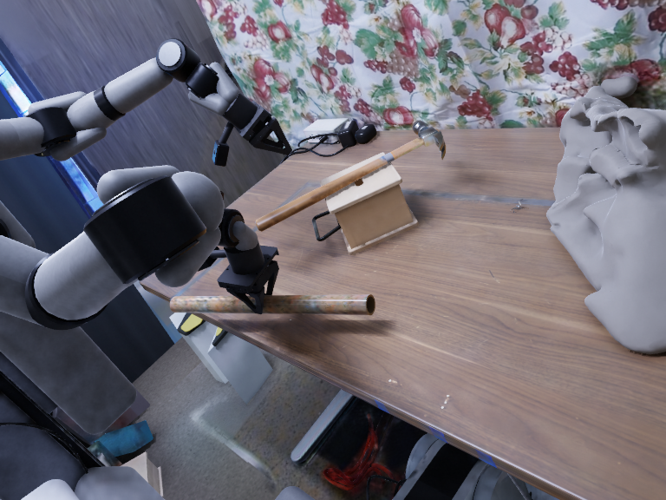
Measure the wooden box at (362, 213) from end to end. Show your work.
Actual size ~ 13.5 cm
Endpoints: (339, 224), (403, 194)
Size in pixels = sqrt((403 - 339)**2 + (224 - 194)**2) = 71 px
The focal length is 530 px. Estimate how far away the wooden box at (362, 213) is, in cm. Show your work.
Distance = focal length * actual size / size in pixels = 530 * 13.5 / 71 = 100.8 cm
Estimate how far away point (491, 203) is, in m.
1.004
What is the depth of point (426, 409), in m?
0.695
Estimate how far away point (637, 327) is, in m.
0.631
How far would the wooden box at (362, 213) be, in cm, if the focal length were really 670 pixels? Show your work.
Distance = focal length * actual size / size in pixels = 670 * 13.5 / 71 = 127.4 cm
